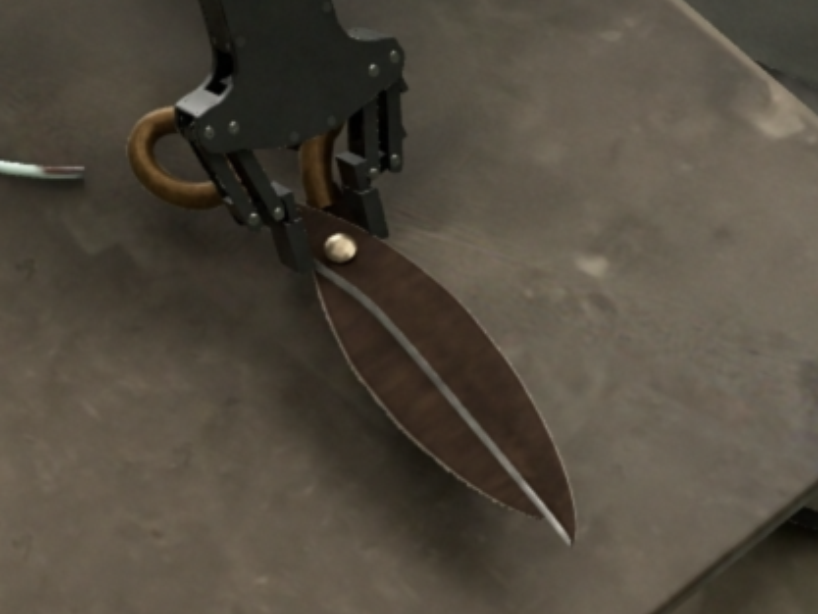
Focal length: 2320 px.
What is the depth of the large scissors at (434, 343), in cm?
87.4
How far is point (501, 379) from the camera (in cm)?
85.8
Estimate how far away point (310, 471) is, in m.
0.893
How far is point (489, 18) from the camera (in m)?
1.010
